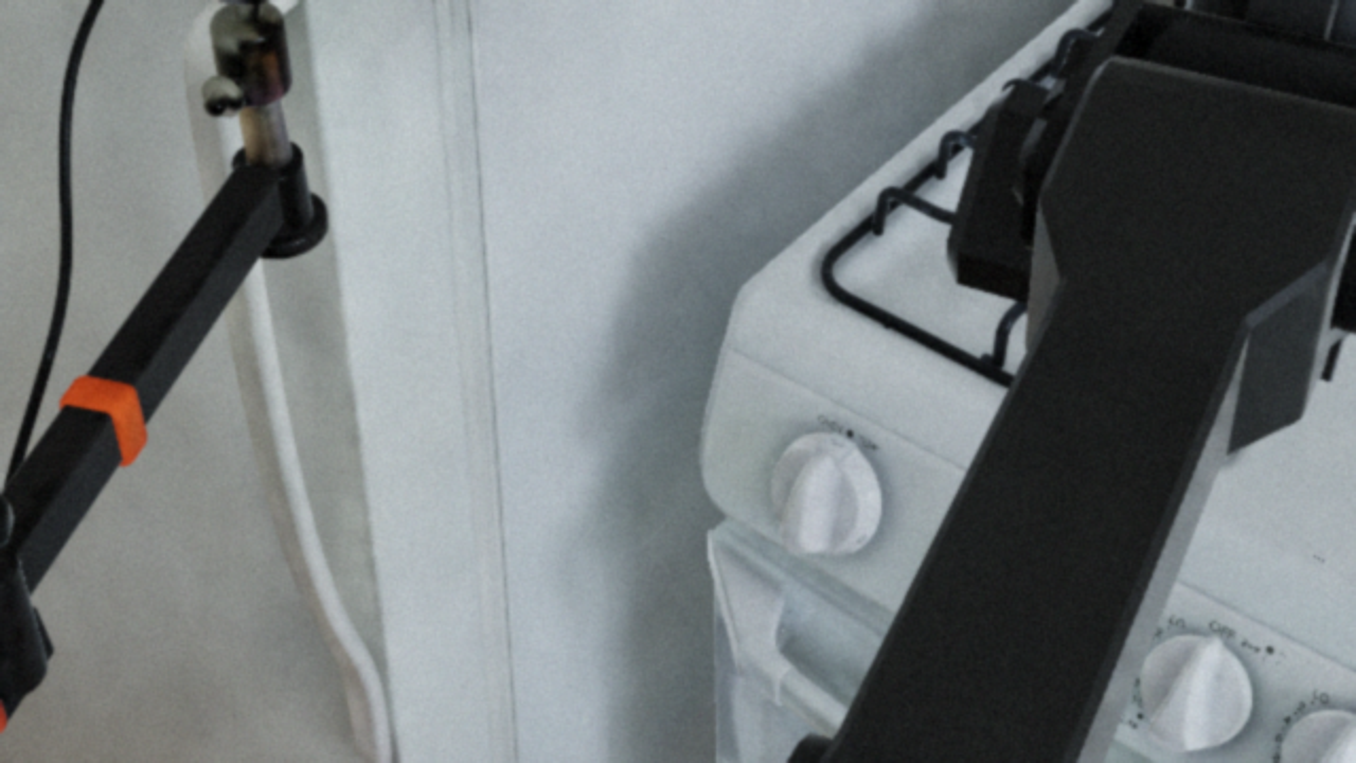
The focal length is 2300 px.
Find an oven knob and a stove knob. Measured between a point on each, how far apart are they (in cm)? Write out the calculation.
Oven knob: pixel (818, 486), depth ≈ 109.5 cm
Stove knob: pixel (1172, 679), depth ≈ 102.2 cm
Difference across the image ≈ 17.4 cm
Depth difference = 109.5 - 102.2 = 7.3 cm
Total distance = √(difference across the image² + depth difference²) = √(17.4² + 7.3²) = 18.9 cm
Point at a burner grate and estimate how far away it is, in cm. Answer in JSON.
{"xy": [884, 202], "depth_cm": 115.9}
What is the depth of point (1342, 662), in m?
0.990
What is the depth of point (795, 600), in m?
1.193
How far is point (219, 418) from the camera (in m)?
1.182
